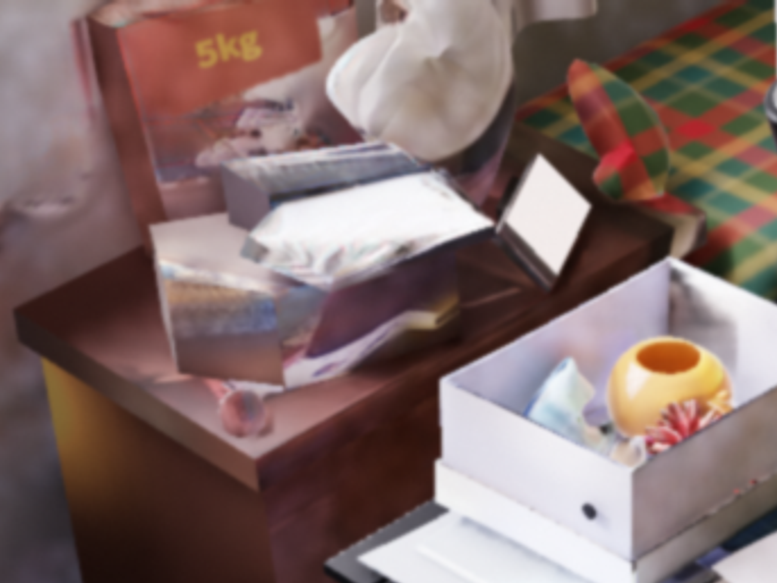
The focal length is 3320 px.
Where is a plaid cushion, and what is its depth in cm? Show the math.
Position in the image: (646, 153)
Edge pixels: (606, 70), (642, 199)
Span in the image = √((642 - 606)² + (199 - 70)²) = 134 px
Physical span ≈ 12.7 cm
Distance = focal length × physical span / span in the image = 3320 × 12.7 / 134 = 314.7 cm
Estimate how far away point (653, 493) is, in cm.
253.6
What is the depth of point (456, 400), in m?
2.61
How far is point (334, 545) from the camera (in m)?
2.93
